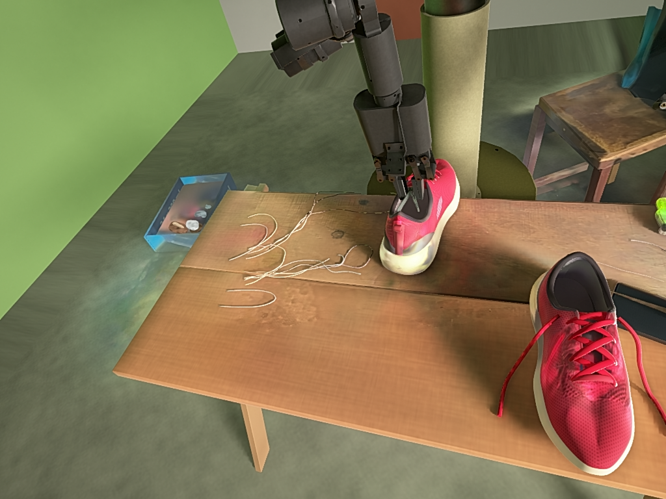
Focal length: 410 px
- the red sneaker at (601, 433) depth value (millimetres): 470
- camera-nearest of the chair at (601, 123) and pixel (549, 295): pixel (549, 295)
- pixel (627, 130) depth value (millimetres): 1176
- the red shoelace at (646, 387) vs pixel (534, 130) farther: pixel (534, 130)
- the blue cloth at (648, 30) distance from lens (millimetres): 1288
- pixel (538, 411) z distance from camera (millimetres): 534
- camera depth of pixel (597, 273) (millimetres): 564
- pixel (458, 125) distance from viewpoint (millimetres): 1103
